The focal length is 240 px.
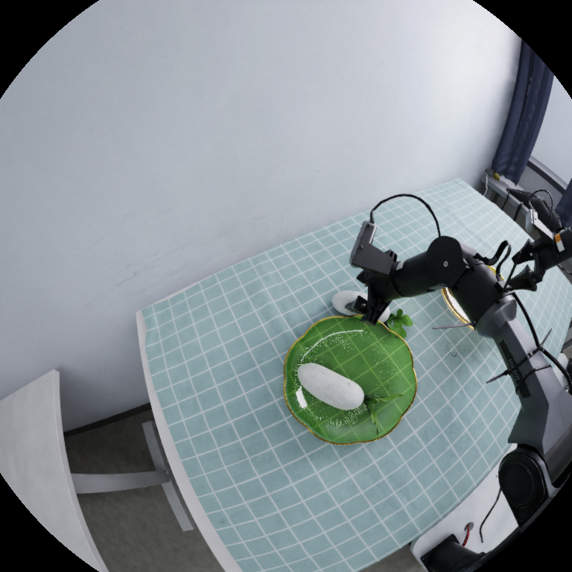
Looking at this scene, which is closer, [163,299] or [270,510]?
[270,510]

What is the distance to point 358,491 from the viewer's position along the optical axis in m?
0.287

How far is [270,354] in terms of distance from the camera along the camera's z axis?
463 mm

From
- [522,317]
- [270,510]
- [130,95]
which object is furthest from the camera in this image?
[522,317]

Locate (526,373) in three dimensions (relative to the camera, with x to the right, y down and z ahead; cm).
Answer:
(21.1, 7.7, 11.7)

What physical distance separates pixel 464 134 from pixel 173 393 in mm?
1310

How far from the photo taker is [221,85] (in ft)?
0.955

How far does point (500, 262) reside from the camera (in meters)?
0.163

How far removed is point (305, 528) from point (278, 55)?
0.842 m

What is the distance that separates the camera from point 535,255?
0.283m

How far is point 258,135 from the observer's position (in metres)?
0.400

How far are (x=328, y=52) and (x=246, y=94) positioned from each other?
7.80 inches

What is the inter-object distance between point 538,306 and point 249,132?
922mm

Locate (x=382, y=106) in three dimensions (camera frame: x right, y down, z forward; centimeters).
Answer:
(24.6, -45.6, 44.2)

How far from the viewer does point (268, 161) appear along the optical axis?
453 mm

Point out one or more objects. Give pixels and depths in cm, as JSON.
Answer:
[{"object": "white radish", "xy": [321, 382], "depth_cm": 37.2}]

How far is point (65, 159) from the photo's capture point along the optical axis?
0.768ft

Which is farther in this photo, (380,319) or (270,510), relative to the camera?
(380,319)
